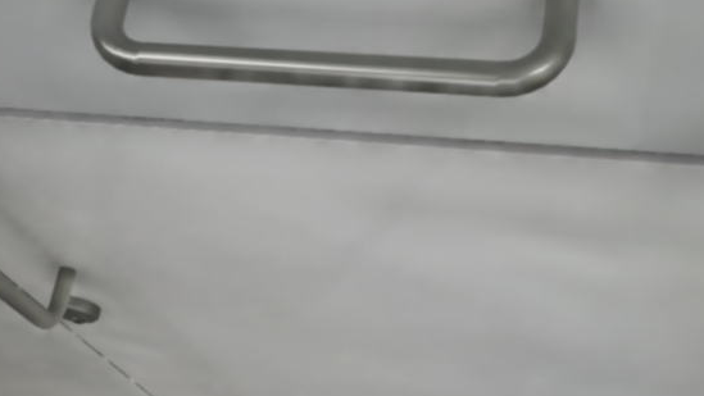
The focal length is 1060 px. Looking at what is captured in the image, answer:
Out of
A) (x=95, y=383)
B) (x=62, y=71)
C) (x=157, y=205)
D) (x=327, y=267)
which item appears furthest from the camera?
(x=95, y=383)

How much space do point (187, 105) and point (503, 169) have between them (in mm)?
95

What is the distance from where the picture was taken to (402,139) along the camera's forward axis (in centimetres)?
31.2

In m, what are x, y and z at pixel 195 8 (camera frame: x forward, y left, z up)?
(0.264, 0.039, 0.047)

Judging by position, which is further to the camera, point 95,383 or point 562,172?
point 95,383

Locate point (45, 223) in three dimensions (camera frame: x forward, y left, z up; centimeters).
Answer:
(42.1, 12.2, -1.0)

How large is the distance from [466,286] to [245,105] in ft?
0.464

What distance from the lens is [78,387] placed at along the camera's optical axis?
27.87 inches

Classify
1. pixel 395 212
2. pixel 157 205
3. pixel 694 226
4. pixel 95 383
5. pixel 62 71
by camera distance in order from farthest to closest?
pixel 95 383
pixel 157 205
pixel 395 212
pixel 694 226
pixel 62 71

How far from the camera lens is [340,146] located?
0.318 metres

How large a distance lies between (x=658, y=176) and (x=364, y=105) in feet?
0.282

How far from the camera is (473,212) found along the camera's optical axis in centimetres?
34.6

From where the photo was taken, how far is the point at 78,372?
664 millimetres

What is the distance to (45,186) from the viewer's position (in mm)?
384

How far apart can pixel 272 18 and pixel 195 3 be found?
1.9 cm

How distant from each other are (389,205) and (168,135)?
7.6cm

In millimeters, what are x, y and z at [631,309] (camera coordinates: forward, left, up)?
(406, -106, -42)

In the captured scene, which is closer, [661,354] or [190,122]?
[190,122]

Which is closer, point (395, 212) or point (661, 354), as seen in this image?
point (395, 212)

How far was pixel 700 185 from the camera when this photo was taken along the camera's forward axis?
30.5cm

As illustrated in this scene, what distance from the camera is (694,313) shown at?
0.399m

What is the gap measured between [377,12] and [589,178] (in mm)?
94

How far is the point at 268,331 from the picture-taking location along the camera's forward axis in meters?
0.511
